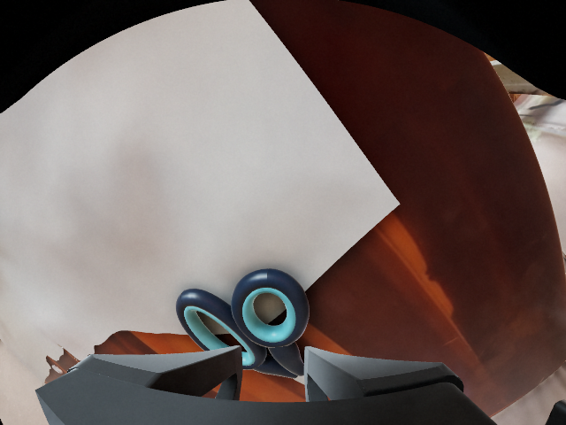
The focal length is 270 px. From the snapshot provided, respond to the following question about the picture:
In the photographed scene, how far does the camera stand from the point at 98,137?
0.13 metres

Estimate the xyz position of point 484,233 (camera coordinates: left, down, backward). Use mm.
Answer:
(-126, 13, -138)

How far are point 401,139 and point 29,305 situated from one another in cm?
39.1

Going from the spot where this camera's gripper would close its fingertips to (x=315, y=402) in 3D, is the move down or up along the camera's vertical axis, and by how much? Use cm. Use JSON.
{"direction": "up", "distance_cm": 3.6}

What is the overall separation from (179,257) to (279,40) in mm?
131

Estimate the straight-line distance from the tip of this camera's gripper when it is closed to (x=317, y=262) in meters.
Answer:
0.06

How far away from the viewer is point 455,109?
0.12m

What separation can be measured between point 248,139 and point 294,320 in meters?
0.10

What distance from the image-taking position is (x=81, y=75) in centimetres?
11.7

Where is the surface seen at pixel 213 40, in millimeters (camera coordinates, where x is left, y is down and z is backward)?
(34, -83, -111)

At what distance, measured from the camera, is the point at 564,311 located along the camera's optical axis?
15.9 centimetres

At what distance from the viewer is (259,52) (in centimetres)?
11.2

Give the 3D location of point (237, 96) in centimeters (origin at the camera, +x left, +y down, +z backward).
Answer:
(2.2, -5.5, -12.0)

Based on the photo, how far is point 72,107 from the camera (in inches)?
4.85

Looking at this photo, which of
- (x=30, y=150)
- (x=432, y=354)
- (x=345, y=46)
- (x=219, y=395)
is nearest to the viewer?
(x=219, y=395)

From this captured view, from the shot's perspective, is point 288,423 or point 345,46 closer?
point 288,423

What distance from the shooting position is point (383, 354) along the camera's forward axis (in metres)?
0.18

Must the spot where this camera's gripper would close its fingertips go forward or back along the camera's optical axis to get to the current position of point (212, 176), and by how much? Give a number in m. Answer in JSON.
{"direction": "forward", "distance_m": 0.026}

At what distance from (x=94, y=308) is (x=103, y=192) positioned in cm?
12.0

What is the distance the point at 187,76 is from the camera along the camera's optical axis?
118 millimetres

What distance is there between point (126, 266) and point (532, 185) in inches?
10.84

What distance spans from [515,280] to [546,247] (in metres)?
0.04

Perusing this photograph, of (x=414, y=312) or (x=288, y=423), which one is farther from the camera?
(x=414, y=312)

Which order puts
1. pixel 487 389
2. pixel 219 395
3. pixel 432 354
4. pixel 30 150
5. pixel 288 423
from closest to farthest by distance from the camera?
pixel 288 423, pixel 219 395, pixel 30 150, pixel 432 354, pixel 487 389

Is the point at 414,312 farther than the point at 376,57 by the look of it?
Yes

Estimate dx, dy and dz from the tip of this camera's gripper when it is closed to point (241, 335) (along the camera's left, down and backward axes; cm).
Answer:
(2.2, 1.4, -5.4)

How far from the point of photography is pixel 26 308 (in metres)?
0.21
